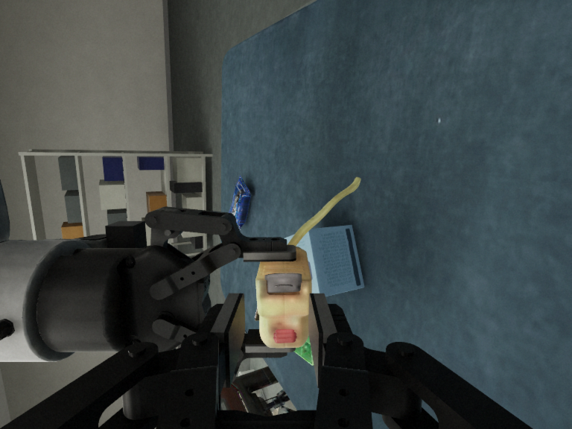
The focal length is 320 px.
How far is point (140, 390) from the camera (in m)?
0.097
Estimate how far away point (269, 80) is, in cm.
62.5
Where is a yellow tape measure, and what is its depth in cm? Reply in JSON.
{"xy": [292, 293], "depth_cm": 19.5}
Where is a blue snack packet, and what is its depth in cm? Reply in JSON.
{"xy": [237, 205], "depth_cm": 75.5}
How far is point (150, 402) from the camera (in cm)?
9.9
